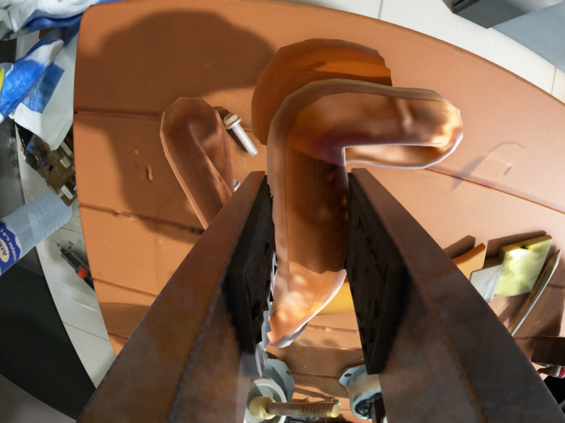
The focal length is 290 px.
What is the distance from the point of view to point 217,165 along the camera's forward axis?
9.1 centimetres

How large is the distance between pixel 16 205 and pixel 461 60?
134.5cm

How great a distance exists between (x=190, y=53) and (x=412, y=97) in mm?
97

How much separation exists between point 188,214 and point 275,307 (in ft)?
0.265

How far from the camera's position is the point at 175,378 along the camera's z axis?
0.066 ft

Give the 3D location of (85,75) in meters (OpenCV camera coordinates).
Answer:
(-0.102, -0.071, 0.116)

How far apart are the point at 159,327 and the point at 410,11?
53.0 cm

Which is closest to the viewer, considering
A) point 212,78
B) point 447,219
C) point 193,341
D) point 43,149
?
point 193,341

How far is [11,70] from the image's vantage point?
0.212m

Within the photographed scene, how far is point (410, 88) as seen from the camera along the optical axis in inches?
2.42

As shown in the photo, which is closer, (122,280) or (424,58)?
(424,58)

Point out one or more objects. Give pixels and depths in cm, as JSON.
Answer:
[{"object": "silver screw", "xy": [234, 119], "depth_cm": 11.6}, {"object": "clear water bottle", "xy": [4, 238], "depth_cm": 35.6}]

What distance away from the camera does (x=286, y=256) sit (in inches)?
2.85

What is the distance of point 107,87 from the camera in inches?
4.67

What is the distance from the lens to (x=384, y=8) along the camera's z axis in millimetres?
371

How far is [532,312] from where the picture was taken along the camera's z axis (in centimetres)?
16.1

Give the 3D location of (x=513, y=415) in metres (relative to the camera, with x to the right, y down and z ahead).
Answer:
(0.017, 0.015, 0.013)

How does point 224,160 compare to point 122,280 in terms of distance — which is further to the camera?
point 122,280
